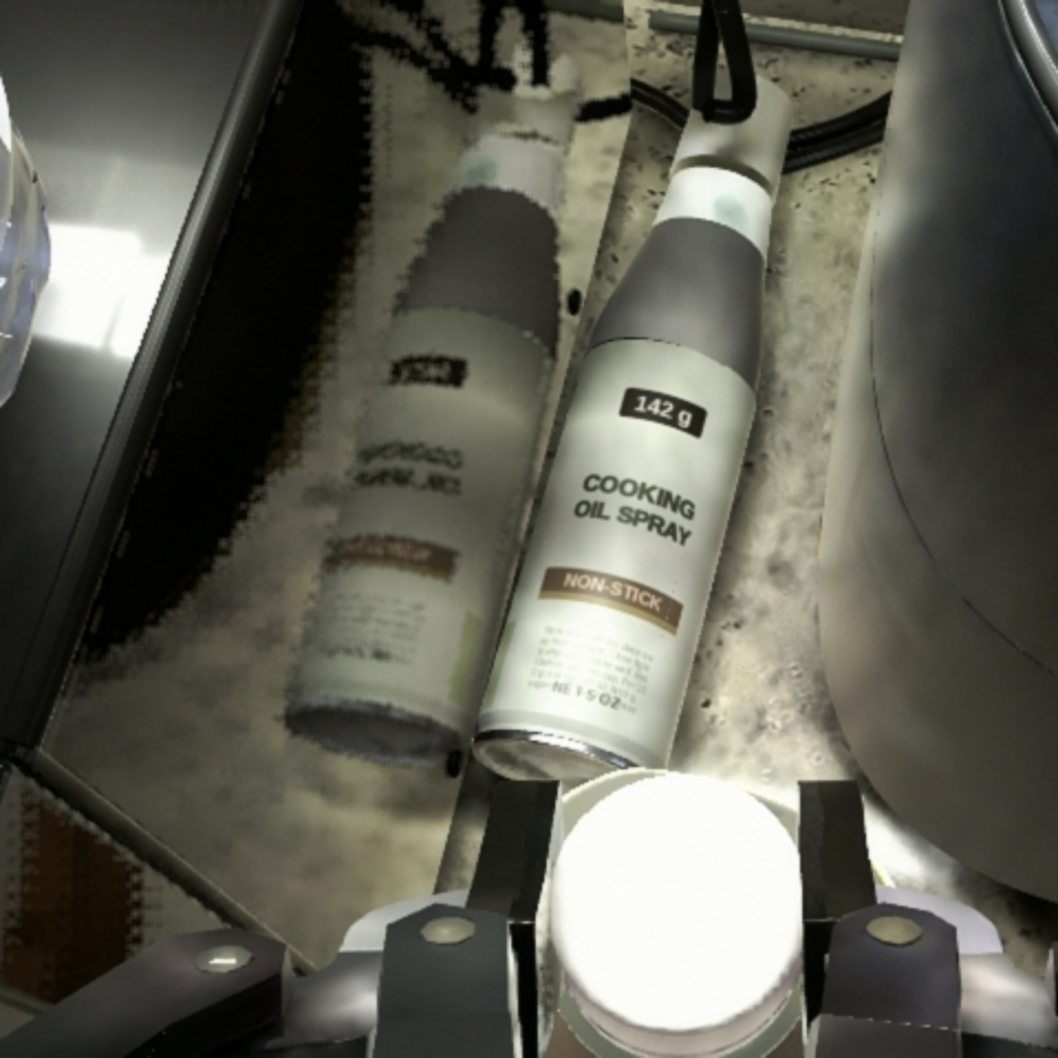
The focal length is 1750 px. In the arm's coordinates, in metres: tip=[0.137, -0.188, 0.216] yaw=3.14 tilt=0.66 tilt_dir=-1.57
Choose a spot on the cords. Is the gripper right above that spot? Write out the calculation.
Cords: pixel (810, 137)
Spot straight below the gripper: (700, 1033)
Error right in the picture ≈ 0.034 m
Error up in the picture ≈ 0.301 m
Picture right, in the arm's axes = (cos(yaw), sin(yaw)) = (cos(3.14), sin(3.14)) = (-1.000, 0.002)
Picture up, in the arm's axes = (-sin(yaw), cos(yaw)) = (-0.002, -1.000)
Move = error right · picture right + error up · picture up = 0.034 · (-1.000, 0.002) + 0.301 · (-0.002, -1.000) = (-0.035, -0.301) m
Goal = tip + move = (0.137, -0.188) + (-0.035, -0.301) = (0.102, -0.489) m
Length of the move = √((-0.035)² + (-0.301)²) = 0.303 m
Lined up (within 0.02 m)? 0.303 ≥ 0.02, so no
